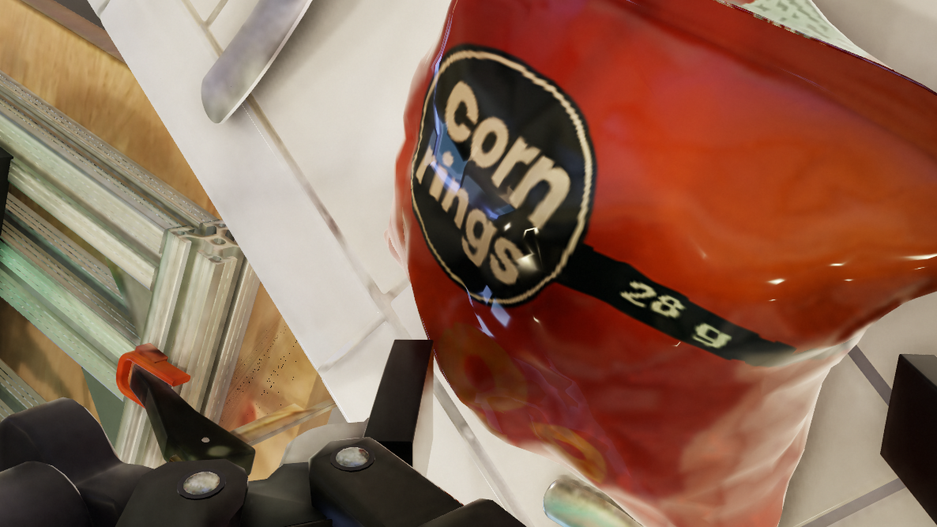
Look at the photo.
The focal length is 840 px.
How should the TCP move, along its own three axes, to reach the surface at <110, 386>?

9.9 inches left; 6.0 inches down; 10.7 inches forward

How far forward of the tool tip is the surface at <201, 8>, along the tool axis?

5.2 inches

Give the two-axis move, ignoring depth, that centers the gripper on the surface at <201, 8>.

5.1 inches left; 2.5 inches up

What's the spacing between the jaw tips and the surface at <169, 400>?

12.7 inches

